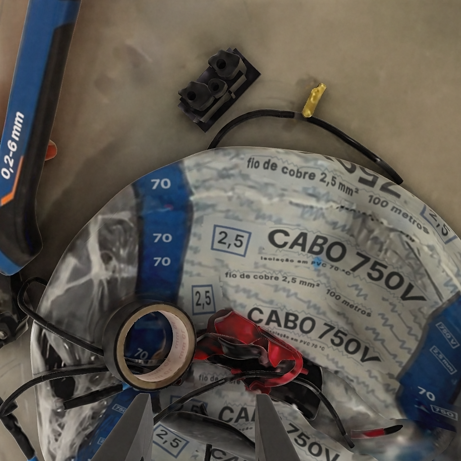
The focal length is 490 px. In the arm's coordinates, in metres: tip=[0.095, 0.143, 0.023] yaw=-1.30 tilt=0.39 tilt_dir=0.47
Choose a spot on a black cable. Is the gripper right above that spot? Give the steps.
Black cable: at (378, 161)
Spot straight below the gripper: (235, 288)
Offset right in the image ≈ 0.071 m
Offset up in the image ≈ 0.063 m
Image right, in the arm's axes = (cos(yaw), sin(yaw)) = (cos(-1.30), sin(-1.30)) = (0.267, -0.964)
Image up, in the arm's axes = (-sin(yaw), cos(yaw)) = (0.964, 0.267)
Move = offset right × image right + offset up × image up = 0.071 × (0.267, -0.964) + 0.063 × (0.964, 0.267) = (0.080, -0.052) m
Target = tip + move = (0.095, 0.143) + (0.080, -0.052) = (0.175, 0.091) m
Length of the move = √(0.080² + (-0.052)²) = 0.095 m
Lined up (within 0.02 m)? 0.095 ≥ 0.02, so no
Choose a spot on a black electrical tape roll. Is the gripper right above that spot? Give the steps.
Black electrical tape roll: at (116, 336)
Spot straight below the gripper: (235, 288)
Offset right in the image ≈ -0.049 m
Offset up in the image ≈ -0.012 m
Image right, in the arm's axes = (cos(yaw), sin(yaw)) = (cos(-1.30), sin(-1.30)) = (0.267, -0.964)
Image up, in the arm's axes = (-sin(yaw), cos(yaw)) = (0.964, 0.267)
Move = offset right × image right + offset up × image up = -0.049 × (0.267, -0.964) + (-0.012) × (0.964, 0.267) = (-0.025, 0.044) m
Target = tip + move = (0.095, 0.143) + (-0.025, 0.044) = (0.070, 0.187) m
Length of the move = √((-0.025)² + 0.044²) = 0.051 m
Lined up (within 0.02 m)? 0.051 ≥ 0.02, so no
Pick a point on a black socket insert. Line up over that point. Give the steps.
Black socket insert: at (237, 70)
Spot straight below the gripper: (235, 288)
Offset right in the image ≈ 0.001 m
Offset up in the image ≈ 0.105 m
Image right, in the arm's axes = (cos(yaw), sin(yaw)) = (cos(-1.30), sin(-1.30)) = (0.267, -0.964)
Image up, in the arm's axes = (-sin(yaw), cos(yaw)) = (0.964, 0.267)
Move = offset right × image right + offset up × image up = 0.001 × (0.267, -0.964) + 0.105 × (0.964, 0.267) = (0.101, 0.027) m
Target = tip + move = (0.095, 0.143) + (0.101, 0.027) = (0.196, 0.170) m
Length of the move = √(0.101² + 0.027²) = 0.105 m
Lined up already (within 0.02 m)? 0.105 ≥ 0.02, so no
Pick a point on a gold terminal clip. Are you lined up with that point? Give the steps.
Gold terminal clip: at (309, 113)
Spot straight below the gripper: (235, 288)
Offset right in the image ≈ 0.035 m
Offset up in the image ≈ 0.086 m
Image right, in the arm's axes = (cos(yaw), sin(yaw)) = (cos(-1.30), sin(-1.30)) = (0.267, -0.964)
Image up, in the arm's axes = (-sin(yaw), cos(yaw)) = (0.964, 0.267)
Move = offset right × image right + offset up × image up = 0.035 × (0.267, -0.964) + 0.086 × (0.964, 0.267) = (0.092, -0.011) m
Target = tip + move = (0.095, 0.143) + (0.092, -0.011) = (0.187, 0.132) m
Length of the move = √(0.092² + (-0.011)²) = 0.093 m
Lined up (within 0.02 m)? 0.093 ≥ 0.02, so no
